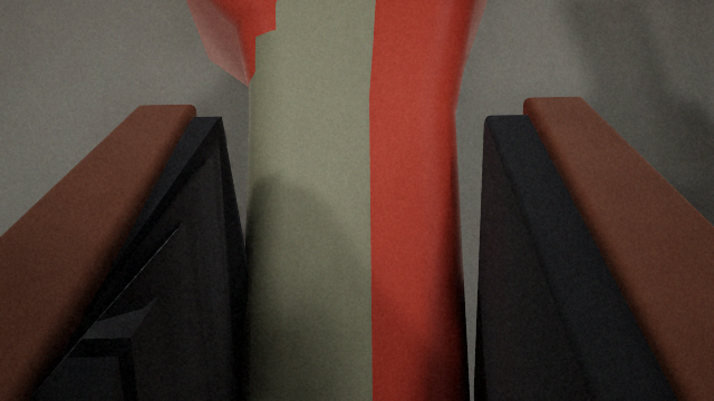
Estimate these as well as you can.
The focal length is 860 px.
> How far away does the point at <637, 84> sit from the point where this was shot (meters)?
0.133 m
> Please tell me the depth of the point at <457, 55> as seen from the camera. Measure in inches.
2.8 in
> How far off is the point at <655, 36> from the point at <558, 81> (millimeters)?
18 mm
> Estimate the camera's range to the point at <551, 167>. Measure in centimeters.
5.1 cm
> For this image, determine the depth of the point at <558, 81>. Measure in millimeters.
134 mm
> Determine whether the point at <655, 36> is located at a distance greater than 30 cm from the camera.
no
